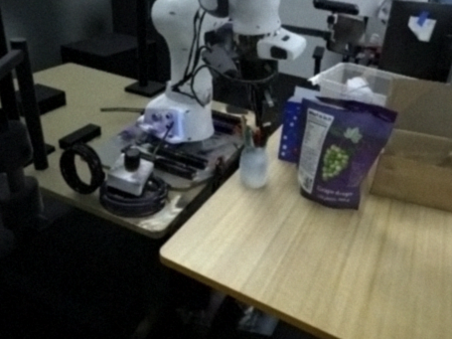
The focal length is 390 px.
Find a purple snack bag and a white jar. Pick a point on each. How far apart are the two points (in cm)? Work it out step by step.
Purple snack bag: pixel (329, 183), depth ~ 81.7 cm
White jar: pixel (252, 174), depth ~ 85.4 cm
Difference across the image ~ 16.0 cm
Depth difference = 85.4 - 81.7 = 3.7 cm
Distance = sqrt(difference across the image**2 + depth difference**2) = sqrt(16.0**2 + 3.7**2) = 16.4 cm
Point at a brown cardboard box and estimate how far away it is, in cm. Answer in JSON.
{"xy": [440, 150], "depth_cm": 96.6}
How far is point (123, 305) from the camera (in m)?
1.36
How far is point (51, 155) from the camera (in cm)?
102.6
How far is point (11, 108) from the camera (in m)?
0.95
